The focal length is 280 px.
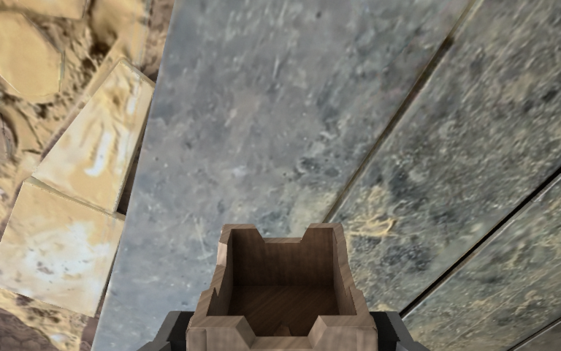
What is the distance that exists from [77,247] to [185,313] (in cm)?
40.3

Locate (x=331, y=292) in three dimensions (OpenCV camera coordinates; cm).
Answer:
(2.8, 6.3, 15.3)

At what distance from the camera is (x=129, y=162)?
1.183 ft

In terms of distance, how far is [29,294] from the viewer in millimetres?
462

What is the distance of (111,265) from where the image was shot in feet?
1.43

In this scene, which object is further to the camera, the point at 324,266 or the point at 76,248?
the point at 76,248

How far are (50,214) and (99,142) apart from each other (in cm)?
13.9

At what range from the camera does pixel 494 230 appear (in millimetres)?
311

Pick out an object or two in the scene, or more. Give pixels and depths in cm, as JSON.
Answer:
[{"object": "slab", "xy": [79, 251], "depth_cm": 42.0}, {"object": "yellow stone", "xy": [27, 60], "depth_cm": 31.5}]

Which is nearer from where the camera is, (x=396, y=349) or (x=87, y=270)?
(x=396, y=349)

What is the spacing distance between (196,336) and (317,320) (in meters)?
0.04

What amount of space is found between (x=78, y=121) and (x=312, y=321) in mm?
348

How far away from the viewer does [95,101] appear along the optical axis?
323mm

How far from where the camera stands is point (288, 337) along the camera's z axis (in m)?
0.10

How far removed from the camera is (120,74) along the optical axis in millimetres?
311

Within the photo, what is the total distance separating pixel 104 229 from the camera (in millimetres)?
401

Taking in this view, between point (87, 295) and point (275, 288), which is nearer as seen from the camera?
point (275, 288)

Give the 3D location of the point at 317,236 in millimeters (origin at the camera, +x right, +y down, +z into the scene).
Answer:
(18, 30, 140)
